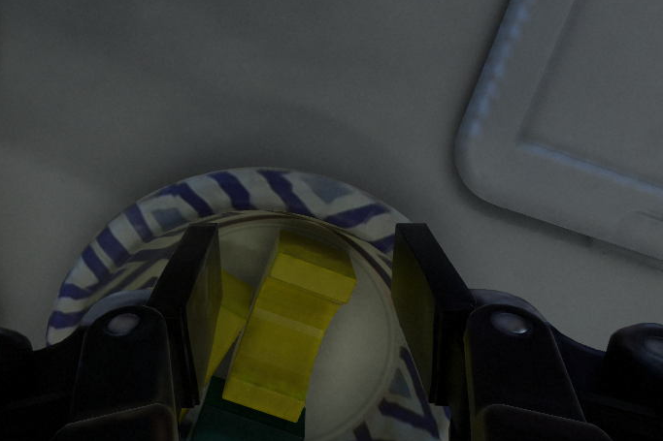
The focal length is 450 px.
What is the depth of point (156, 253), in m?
0.16
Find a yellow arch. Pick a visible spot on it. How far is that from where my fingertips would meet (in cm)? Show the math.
Where the fingertips would meet: at (306, 252), depth ≈ 11.6 cm
Yellow arch: at (301, 283), depth ≈ 15.3 cm
Forward = object depth - fingertip depth = 15.3 - 11.6 = 3.7 cm
Right of the fingertips ≈ 0.0 cm
Down from the fingertips ≈ 1.6 cm
Distance = √(forward² + right² + down²) = √(3.7² + 0.0² + 1.6²) = 4.0 cm
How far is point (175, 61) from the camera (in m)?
0.17
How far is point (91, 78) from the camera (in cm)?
17.2
